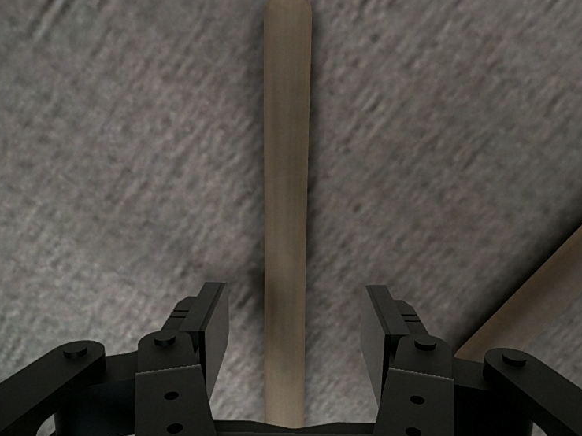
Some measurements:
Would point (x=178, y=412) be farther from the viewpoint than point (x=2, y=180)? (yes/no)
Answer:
no
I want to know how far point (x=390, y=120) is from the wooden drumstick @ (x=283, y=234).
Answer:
54 mm
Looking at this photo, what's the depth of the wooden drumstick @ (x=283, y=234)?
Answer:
163 mm
